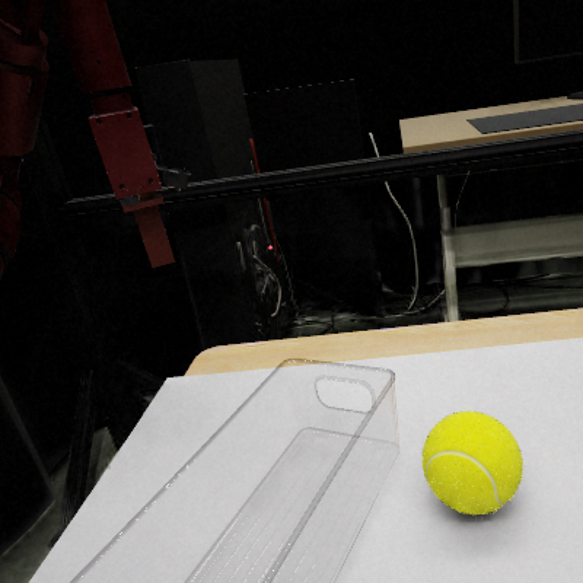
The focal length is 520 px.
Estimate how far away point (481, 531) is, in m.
0.341
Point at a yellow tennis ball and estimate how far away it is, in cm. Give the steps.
Location: (464, 483)
Opposite edges: (473, 409), (473, 515)
Span in the image = 515 - 409 = 106 px
Real span ~ 6.5 cm
Distance from the camera = focal length * real span / span in the image = 520 * 6.5 / 106 = 31.9 cm
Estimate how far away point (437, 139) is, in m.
1.342
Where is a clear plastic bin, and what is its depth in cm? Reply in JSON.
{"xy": [263, 487], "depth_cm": 39.8}
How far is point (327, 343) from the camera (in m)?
0.641
